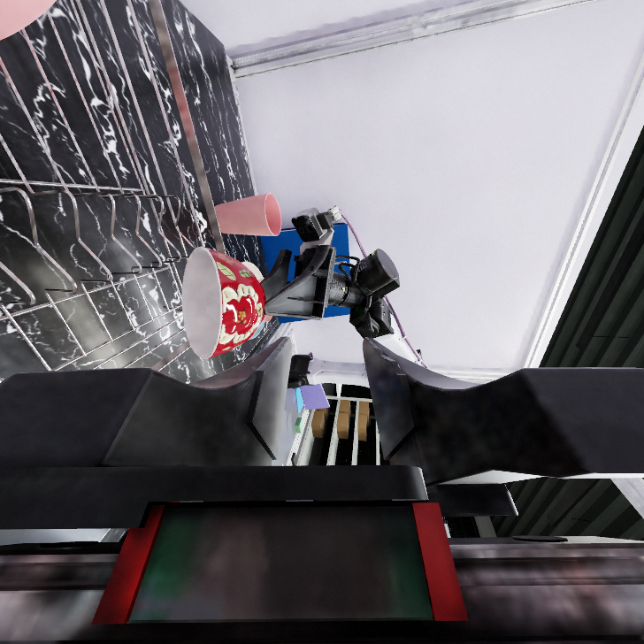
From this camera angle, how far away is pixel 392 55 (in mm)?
553

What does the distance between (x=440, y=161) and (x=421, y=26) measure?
27.7cm

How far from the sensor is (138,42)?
335 mm

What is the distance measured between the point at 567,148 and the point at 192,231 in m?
0.943

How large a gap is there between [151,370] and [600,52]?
3.296ft

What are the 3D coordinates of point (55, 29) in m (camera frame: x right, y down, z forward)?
(-0.267, -0.294, 0.228)

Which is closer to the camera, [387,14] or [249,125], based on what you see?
[387,14]

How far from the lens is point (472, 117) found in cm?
57.8

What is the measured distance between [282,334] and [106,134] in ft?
2.239

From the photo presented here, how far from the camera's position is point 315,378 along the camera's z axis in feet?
2.073

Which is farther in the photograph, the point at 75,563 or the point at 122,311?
the point at 122,311

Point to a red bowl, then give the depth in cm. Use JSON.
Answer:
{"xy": [211, 310], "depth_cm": 30.2}

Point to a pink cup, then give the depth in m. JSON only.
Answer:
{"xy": [245, 218], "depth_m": 0.474}

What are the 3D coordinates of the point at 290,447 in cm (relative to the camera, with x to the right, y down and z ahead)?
(-13.0, 52.4, 98.2)

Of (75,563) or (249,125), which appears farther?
(249,125)

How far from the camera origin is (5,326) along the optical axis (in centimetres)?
22.6

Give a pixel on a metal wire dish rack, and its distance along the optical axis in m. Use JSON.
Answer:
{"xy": [112, 284], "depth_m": 0.286}

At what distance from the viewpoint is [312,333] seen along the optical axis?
1.021m

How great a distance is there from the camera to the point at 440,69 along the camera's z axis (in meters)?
0.548

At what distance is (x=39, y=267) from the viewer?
0.246 m
